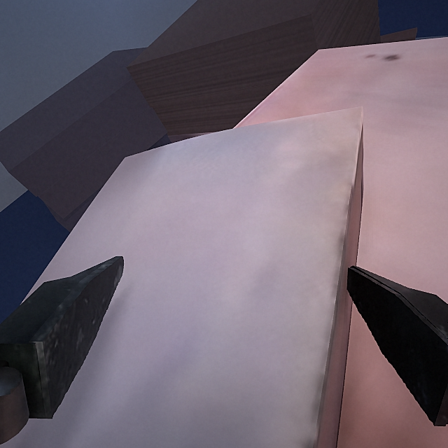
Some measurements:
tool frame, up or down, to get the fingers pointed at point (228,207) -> Up
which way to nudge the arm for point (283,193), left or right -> Right
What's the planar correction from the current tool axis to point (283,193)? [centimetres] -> Right 2.2 cm / up 2.5 cm
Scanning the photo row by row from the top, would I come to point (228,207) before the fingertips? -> Yes
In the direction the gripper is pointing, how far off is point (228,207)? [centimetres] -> Approx. 2.3 cm
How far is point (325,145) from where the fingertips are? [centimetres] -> Approx. 7.0 cm
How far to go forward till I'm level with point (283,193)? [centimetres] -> Approx. 1.5 cm
